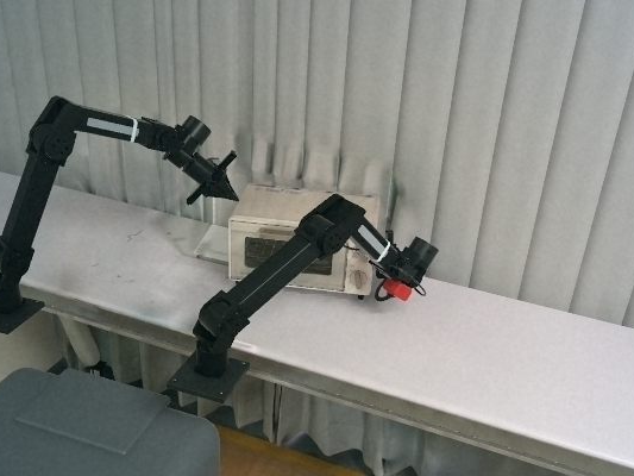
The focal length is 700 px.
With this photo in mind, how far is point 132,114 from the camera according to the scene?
204.2 centimetres

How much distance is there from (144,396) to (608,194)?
3.728 ft

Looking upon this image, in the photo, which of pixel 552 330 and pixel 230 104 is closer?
pixel 552 330

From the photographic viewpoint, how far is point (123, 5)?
6.225 ft

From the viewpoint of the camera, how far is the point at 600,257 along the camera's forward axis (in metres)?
1.69

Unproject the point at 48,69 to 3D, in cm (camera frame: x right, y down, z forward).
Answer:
(-79.3, -49.7, 208.9)

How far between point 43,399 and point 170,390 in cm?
108.6

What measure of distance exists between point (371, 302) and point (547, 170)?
53.4cm

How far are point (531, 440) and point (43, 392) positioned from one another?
108.7 centimetres

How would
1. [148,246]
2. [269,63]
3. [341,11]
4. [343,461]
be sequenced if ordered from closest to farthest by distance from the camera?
[341,11] < [269,63] < [148,246] < [343,461]

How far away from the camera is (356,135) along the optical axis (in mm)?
1801

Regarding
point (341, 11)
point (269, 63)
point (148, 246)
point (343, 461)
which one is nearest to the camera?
point (341, 11)

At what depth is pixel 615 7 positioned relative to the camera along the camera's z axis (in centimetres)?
145.3

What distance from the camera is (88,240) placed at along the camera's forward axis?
6.466ft

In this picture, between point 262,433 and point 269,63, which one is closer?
point 269,63

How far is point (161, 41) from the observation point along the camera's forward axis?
190.1cm

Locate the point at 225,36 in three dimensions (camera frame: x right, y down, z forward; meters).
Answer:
(-0.236, -0.521, 1.822)

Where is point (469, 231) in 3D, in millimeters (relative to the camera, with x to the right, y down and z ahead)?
(390, -17, 1797)

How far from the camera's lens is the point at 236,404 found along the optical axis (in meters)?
2.30

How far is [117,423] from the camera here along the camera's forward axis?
4.660 ft

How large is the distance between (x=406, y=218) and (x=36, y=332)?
4.681 feet

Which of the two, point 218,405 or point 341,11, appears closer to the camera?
point 341,11

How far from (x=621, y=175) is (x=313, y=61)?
0.78m
